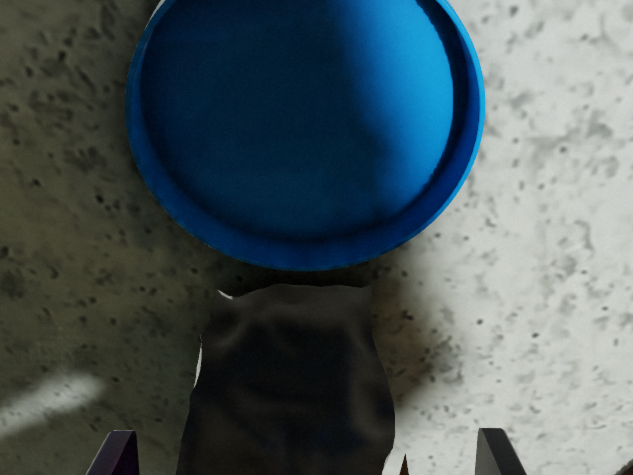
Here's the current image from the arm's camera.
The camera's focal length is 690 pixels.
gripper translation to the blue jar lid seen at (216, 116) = Left by 2.6 cm; up by 8.2 cm; forward by 3.3 cm
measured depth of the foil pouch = 20.1 cm
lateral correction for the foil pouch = Left by 0.6 cm
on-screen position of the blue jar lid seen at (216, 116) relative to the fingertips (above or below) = Above
